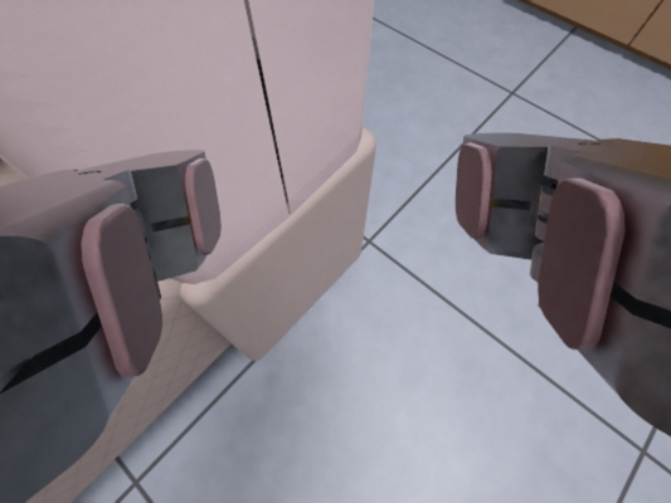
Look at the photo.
the surface at x=633, y=64 depth from viewpoint (centimetres) = 106
the surface at x=473, y=460 depth from viewpoint (centimetres) = 63
the surface at x=112, y=341 depth from viewpoint (centimetres) = 6
the surface at x=563, y=429 depth from viewpoint (centimetres) = 66
the surface at x=514, y=387 depth from viewpoint (centimetres) = 68
the surface at x=594, y=494 depth from viewpoint (centimetres) = 61
the surface at x=632, y=27 distance to camera (centimetres) = 99
Euclidean distance the surface at x=473, y=460 to the surface at x=112, y=341 (centimetres) = 72
